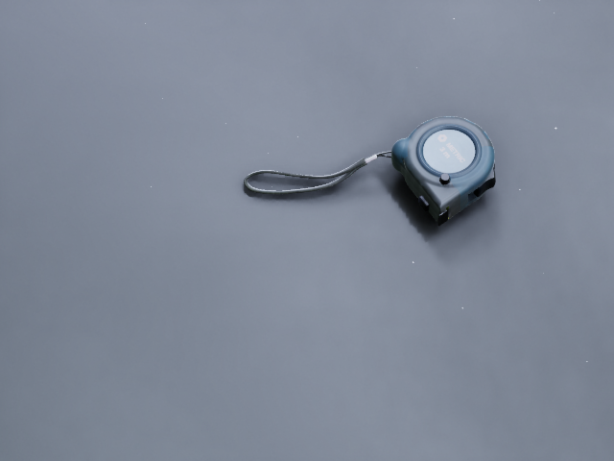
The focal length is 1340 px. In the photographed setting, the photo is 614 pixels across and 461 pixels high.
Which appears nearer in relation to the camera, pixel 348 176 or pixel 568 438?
pixel 568 438

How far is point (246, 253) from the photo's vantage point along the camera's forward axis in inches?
34.51

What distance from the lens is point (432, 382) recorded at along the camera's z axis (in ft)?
2.706

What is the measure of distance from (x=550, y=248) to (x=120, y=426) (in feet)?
0.984

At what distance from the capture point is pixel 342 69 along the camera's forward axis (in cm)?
96.1

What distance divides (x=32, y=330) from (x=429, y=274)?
10.07 inches

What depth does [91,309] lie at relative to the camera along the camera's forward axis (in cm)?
85.4

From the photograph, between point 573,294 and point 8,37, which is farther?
point 8,37

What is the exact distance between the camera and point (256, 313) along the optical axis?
85.2 centimetres

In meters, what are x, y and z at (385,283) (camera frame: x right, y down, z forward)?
(0.050, 0.034, 0.863)

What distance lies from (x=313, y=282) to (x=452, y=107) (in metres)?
0.174

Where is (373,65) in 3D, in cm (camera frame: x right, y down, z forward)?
(4.8, -11.8, 96.2)

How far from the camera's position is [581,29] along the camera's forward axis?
3.217ft

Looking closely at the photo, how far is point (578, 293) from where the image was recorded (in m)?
0.859

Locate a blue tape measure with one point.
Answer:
[460,159]

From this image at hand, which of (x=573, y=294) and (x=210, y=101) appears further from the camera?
(x=210, y=101)

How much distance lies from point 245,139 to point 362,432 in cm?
23.3

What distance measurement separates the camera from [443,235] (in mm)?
883
